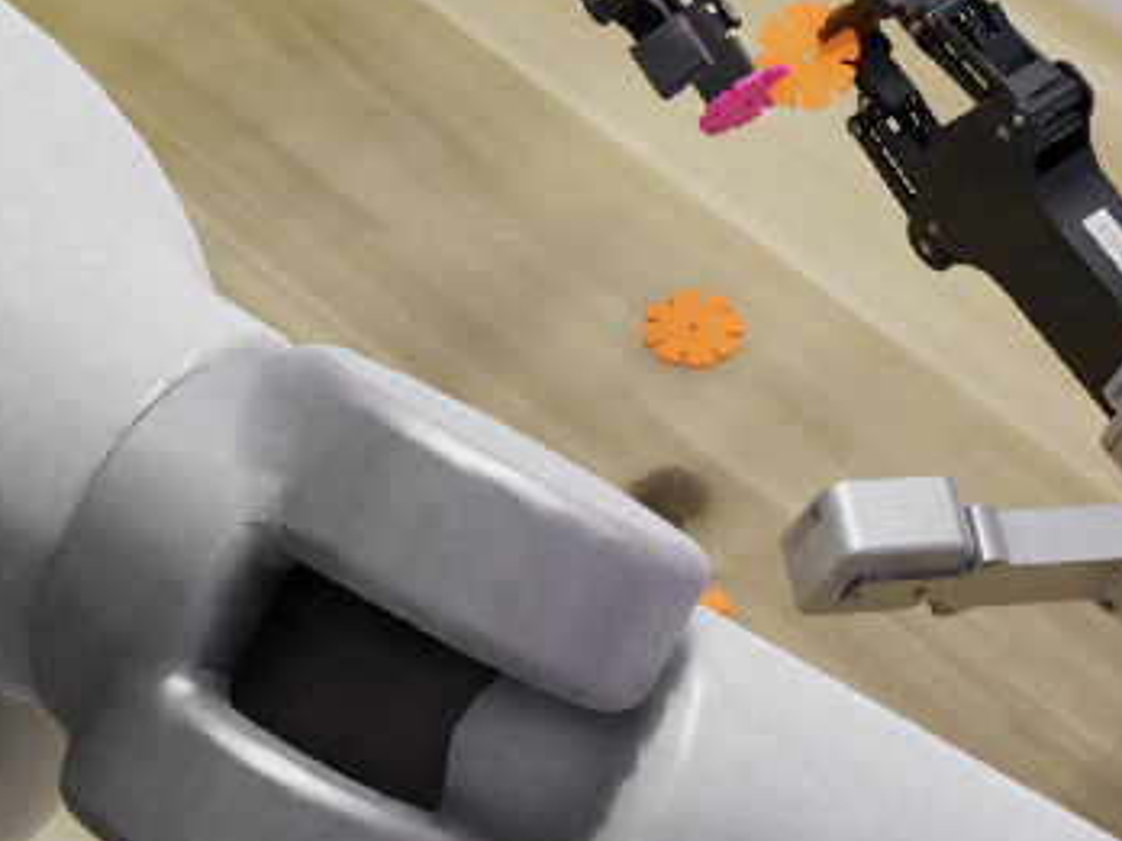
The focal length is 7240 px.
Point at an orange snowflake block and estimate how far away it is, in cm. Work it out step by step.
Location: (672, 339)
Opposite edges: (641, 328), (741, 328)
Size in the image = 741 - 641 = 100 px
True size ≈ 3.2 cm
Depth = focal length * true size / size in the image = 7240 * 3.2 / 100 = 231.7 cm
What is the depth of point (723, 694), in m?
1.625
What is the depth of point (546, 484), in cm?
157.8
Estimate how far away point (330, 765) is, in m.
1.591
